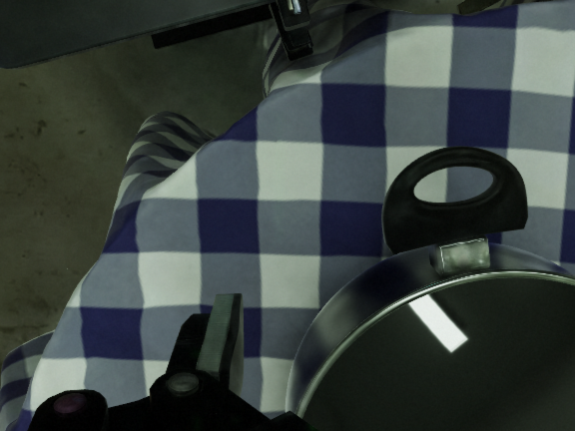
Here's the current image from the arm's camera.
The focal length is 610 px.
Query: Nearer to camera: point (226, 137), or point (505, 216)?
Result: point (505, 216)
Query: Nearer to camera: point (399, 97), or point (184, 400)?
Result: point (184, 400)
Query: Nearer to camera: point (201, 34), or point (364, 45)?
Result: point (364, 45)
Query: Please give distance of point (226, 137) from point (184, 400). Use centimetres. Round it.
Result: roughly 33 cm
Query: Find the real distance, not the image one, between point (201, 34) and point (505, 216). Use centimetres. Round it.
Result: roughly 80 cm
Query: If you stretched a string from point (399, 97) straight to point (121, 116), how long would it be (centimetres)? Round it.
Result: roughly 83 cm
